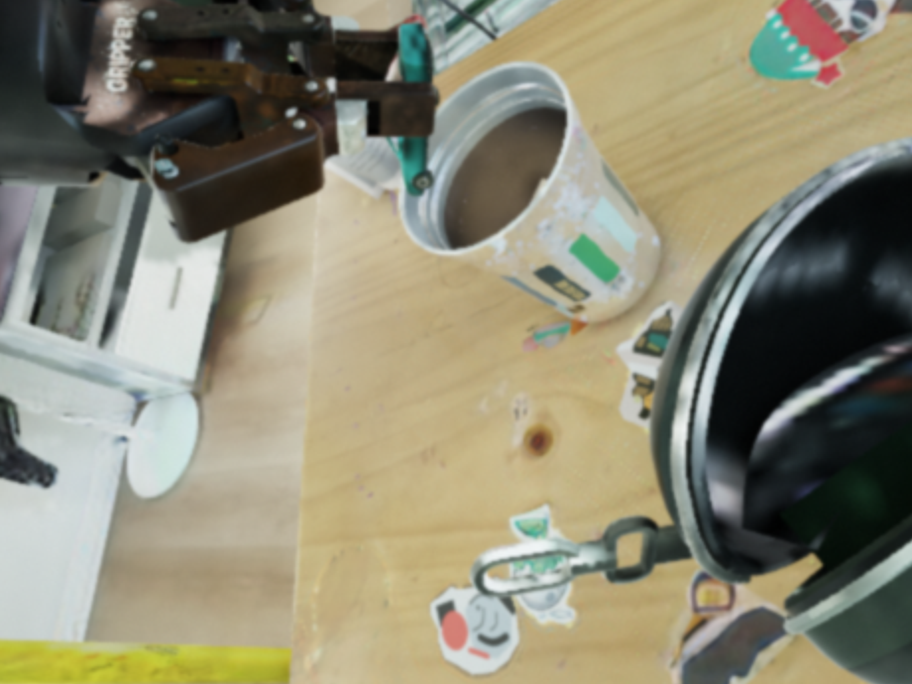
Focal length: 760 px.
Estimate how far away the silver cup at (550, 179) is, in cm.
35.7
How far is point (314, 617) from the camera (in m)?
0.509
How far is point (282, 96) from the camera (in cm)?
27.3
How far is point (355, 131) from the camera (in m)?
0.283
